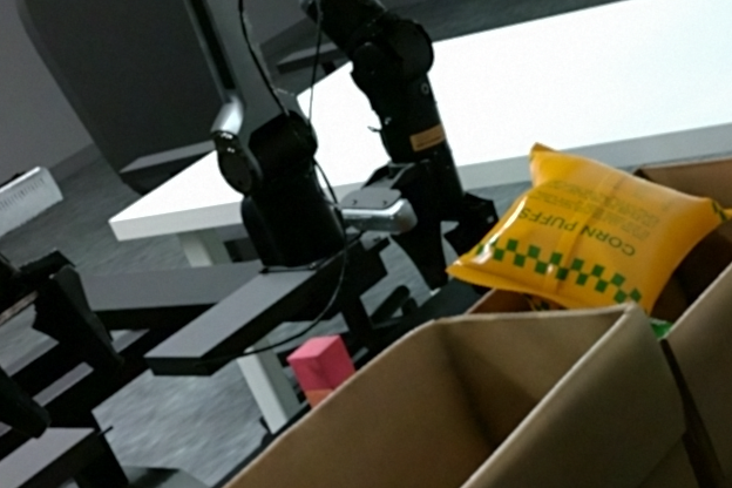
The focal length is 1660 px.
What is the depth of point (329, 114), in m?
2.559
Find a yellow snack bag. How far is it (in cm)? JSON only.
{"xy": [554, 246], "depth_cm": 119.8}
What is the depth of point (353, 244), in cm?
174.1
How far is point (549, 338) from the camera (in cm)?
112.6
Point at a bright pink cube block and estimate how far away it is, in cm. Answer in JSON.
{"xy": [331, 359], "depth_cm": 145.6}
